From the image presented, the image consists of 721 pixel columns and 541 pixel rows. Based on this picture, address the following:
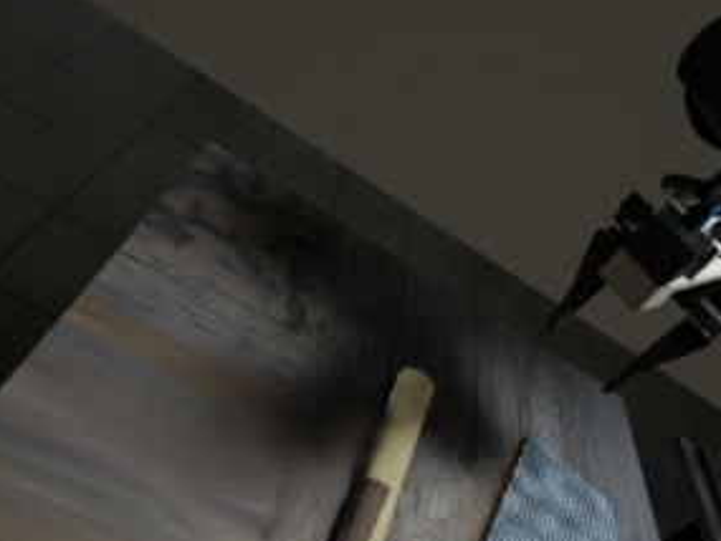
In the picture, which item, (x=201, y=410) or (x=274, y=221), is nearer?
(x=201, y=410)

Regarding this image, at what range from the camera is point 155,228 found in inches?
20.17

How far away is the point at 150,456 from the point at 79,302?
11.1 cm

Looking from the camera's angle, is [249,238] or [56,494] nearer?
[56,494]

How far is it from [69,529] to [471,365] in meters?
0.37

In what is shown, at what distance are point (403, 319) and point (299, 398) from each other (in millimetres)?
165

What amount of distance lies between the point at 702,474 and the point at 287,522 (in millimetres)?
506

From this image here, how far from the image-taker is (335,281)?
1.928 feet

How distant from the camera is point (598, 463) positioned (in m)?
0.61

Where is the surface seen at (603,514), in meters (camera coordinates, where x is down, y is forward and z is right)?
(0.197, 0.527, 0.196)

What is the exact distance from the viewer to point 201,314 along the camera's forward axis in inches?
18.61

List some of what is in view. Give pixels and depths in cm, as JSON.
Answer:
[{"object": "rectangular block", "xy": [535, 519], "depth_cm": 47.8}]

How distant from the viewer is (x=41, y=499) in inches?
12.88

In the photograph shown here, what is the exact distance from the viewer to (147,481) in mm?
361

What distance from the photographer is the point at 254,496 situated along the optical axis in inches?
15.27

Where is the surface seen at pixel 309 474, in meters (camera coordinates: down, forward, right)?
(0.127, 0.421, -0.031)

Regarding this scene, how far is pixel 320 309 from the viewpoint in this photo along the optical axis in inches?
21.57

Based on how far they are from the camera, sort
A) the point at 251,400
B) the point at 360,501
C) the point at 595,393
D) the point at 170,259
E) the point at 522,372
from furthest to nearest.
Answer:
the point at 595,393 → the point at 522,372 → the point at 170,259 → the point at 251,400 → the point at 360,501
